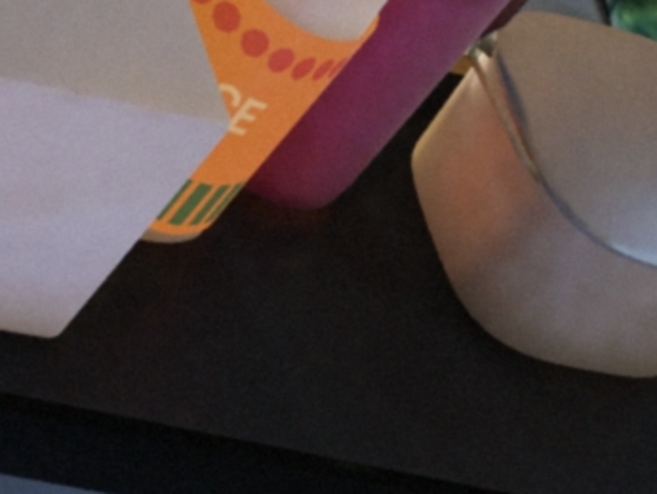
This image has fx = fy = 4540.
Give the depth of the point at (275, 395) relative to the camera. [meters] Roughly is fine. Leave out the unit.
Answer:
1.4
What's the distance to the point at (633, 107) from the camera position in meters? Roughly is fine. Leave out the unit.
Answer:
1.5
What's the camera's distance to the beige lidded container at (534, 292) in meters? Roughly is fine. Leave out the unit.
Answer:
1.4
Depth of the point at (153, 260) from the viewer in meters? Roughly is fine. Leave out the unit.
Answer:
1.4
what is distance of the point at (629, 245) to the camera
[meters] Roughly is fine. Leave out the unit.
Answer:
1.4
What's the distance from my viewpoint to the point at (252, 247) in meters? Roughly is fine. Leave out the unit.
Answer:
1.4
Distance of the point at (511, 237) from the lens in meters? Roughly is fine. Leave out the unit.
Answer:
1.4
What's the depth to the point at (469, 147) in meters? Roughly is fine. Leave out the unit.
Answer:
1.5
